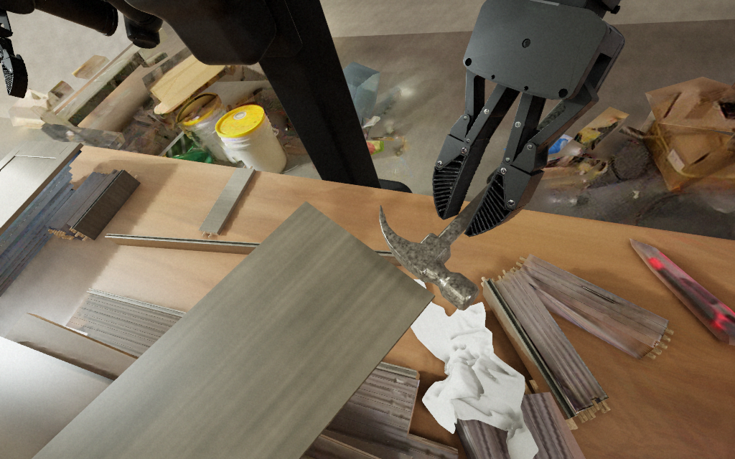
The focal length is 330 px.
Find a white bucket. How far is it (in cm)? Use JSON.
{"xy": [255, 143], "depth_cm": 196.3}
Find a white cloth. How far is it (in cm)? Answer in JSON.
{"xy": [476, 362], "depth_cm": 46.1}
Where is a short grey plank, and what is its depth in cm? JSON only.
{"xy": [227, 209], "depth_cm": 84.6}
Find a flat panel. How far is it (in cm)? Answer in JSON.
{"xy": [263, 323], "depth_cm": 37.6}
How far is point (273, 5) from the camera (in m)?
0.678
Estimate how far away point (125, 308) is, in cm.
72.3
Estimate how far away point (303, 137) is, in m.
1.077
